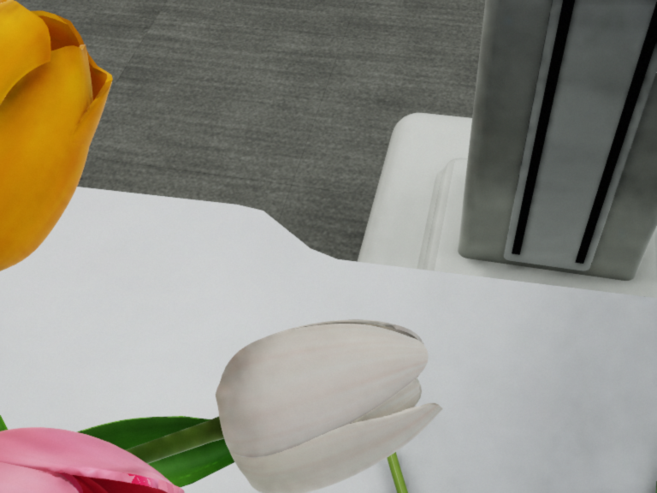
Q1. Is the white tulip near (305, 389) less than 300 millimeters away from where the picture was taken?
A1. yes

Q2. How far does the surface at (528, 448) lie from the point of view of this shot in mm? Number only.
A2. 375

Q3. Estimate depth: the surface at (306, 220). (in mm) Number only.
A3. 1445

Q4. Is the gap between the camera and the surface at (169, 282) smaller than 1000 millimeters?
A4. yes

